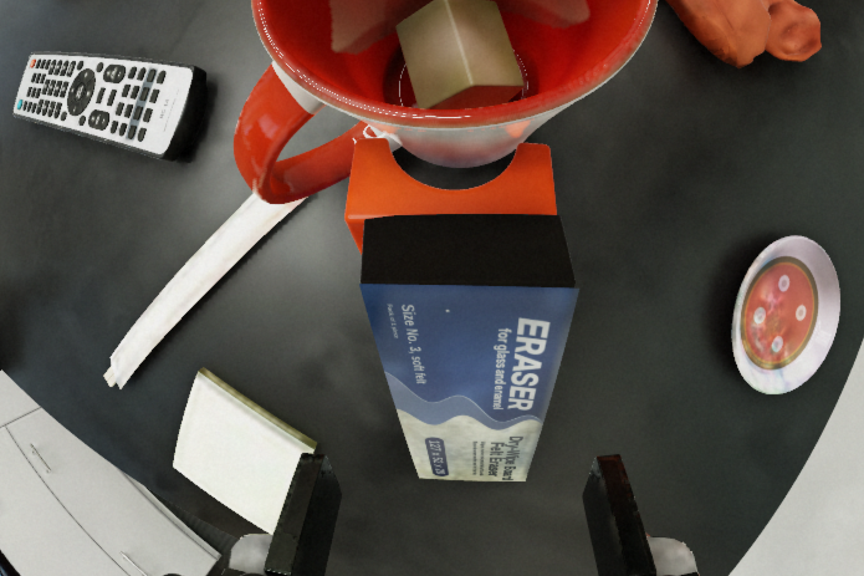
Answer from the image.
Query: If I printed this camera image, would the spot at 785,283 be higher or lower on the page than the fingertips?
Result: higher
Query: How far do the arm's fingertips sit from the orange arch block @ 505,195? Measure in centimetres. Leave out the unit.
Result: 7.5
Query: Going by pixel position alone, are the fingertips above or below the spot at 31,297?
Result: below
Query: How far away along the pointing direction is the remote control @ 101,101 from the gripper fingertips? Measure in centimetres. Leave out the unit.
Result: 11.0
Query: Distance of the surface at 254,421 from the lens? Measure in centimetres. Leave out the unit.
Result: 19.3
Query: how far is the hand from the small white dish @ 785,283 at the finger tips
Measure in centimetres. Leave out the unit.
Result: 19.8
